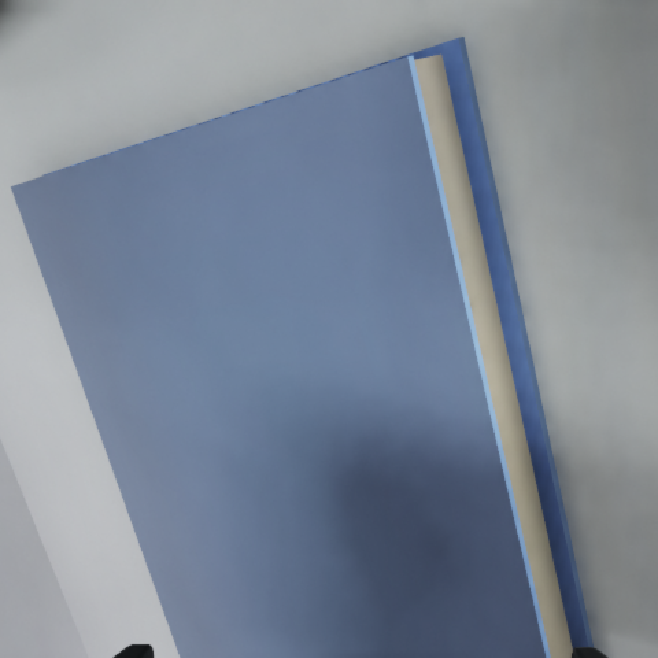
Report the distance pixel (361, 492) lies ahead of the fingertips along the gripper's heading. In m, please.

0.056 m

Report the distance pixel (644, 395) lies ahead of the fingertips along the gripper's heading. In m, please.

0.027 m

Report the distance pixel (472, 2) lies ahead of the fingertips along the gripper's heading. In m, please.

0.042 m

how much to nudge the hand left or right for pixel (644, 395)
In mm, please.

right: 43 mm

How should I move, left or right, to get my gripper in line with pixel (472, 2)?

right

